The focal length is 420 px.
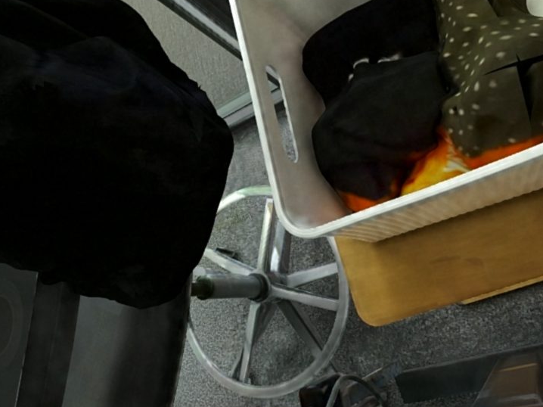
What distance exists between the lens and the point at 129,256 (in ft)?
1.26

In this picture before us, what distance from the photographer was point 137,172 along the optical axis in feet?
1.08

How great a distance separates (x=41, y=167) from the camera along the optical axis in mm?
270

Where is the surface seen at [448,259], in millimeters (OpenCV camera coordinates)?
(184, 58, 418)

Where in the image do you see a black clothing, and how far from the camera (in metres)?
(370, 135), 0.387 metres

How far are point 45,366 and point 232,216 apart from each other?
42.81 inches

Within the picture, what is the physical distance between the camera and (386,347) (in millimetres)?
1081

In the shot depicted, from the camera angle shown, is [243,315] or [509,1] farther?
[243,315]

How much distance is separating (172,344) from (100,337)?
110mm

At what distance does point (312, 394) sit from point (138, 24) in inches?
14.44

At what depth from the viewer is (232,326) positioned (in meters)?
1.38

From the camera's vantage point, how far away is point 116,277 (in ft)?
1.24

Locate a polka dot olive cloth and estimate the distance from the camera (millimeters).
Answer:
[526, 82], 320 millimeters

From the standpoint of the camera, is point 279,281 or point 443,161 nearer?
point 443,161

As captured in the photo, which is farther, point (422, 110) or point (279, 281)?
point (279, 281)

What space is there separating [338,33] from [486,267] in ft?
0.92

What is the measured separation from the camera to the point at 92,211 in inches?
13.61

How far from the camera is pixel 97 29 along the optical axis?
0.37 metres

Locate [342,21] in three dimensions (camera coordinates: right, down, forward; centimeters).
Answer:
(7.5, -19.0, 43.6)
